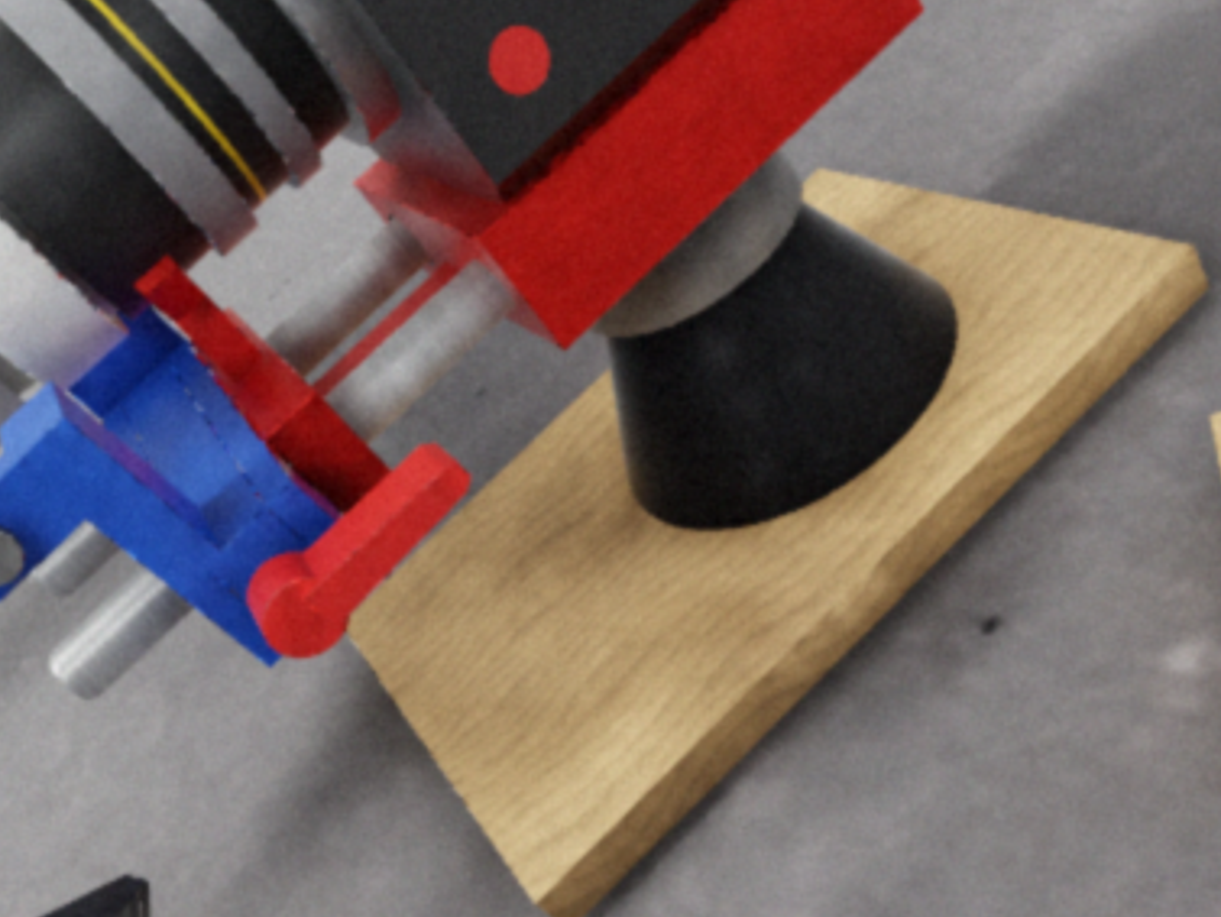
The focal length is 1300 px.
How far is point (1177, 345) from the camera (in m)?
0.272
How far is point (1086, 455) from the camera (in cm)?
26.6
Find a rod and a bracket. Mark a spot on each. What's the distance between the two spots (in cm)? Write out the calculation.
Rod: pixel (380, 257), depth ~ 28.1 cm
Bracket: pixel (150, 490), depth ~ 20.3 cm
Offset in the image plane ~ 5.7 cm
Depth offset = 28.1 - 20.3 = 7.8 cm
Distance = sqrt(offset in the image plane**2 + depth offset**2) = sqrt(5.7**2 + 7.8**2) = 9.7 cm
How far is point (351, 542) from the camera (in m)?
0.203
